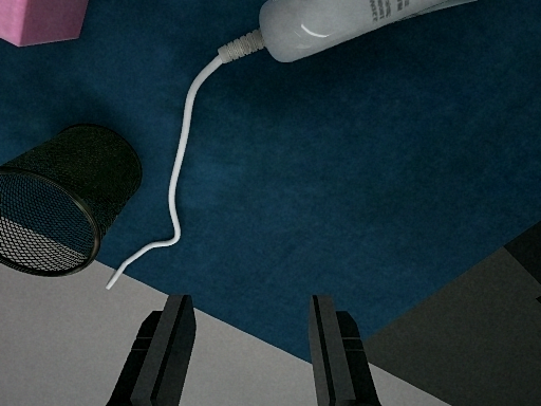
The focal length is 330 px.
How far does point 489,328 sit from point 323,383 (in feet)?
5.931

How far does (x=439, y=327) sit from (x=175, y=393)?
5.554 ft

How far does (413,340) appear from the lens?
1.548 m

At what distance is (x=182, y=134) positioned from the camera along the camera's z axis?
249mm

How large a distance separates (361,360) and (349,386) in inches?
0.49

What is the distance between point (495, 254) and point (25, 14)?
5.005 feet

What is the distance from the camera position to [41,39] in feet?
0.668

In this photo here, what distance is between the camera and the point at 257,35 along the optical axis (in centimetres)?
20.5

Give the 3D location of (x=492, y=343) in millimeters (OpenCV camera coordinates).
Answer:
(1064, 670, 1558)

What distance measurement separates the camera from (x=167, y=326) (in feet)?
0.330

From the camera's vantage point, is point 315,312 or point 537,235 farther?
point 537,235

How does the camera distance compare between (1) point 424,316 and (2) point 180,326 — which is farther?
(1) point 424,316

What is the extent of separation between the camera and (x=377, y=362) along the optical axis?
1.632 metres

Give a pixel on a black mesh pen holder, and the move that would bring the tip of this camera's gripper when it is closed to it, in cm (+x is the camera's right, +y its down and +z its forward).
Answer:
(112, 164), offset (-11.6, -7.2, 13.9)

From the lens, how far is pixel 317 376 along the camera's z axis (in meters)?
0.102

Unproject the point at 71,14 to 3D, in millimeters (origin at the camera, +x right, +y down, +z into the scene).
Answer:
(-135, -128, 221)

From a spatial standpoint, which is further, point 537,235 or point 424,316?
point 424,316

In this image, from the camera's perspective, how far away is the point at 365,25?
16.1cm
